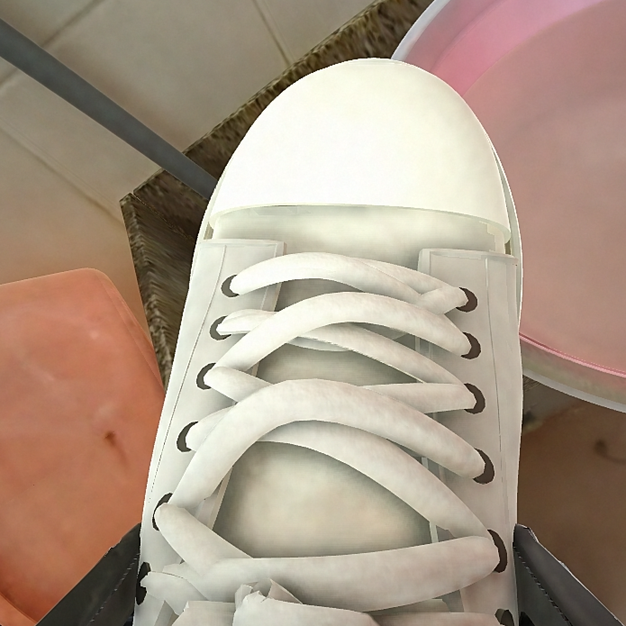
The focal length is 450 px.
[request] Which object, the point at <493, 51> or the white sneaker located at <289, 412>, has more distance to the camera?
[reply] point at <493, 51>
[request] How far is the point at <493, 51> away from the white sneaker located at <289, 412>? Give it in centimetres. Just the number.
[reply] 28
[request] Which is the more faraway one, the point at <10, 366> or the point at <344, 457>?
[reply] point at <10, 366>
[request] How far off is the point at <76, 594> from whoever took this picture? Give it in centimetres. Just the number.
[reply] 7
[request] whats closer to the camera the point at <348, 364> or the point at <313, 424>
[reply] point at <313, 424>
